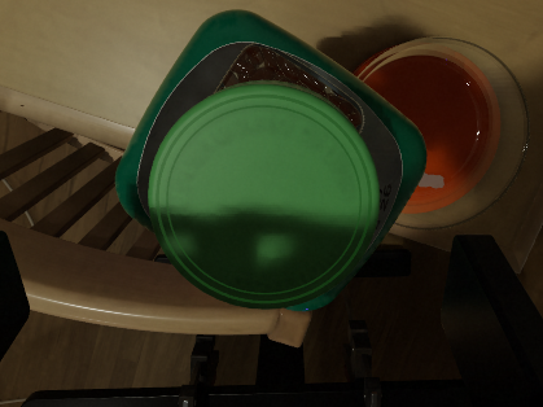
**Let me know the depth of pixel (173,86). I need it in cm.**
14.9 cm.

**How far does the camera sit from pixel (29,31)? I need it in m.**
The camera is 0.461 m from pixel (29,31).

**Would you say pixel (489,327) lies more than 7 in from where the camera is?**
no

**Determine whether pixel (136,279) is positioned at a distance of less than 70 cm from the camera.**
yes

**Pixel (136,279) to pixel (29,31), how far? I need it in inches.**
I get 9.5 in.

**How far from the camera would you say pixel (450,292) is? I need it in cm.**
Estimated at 9.7 cm.

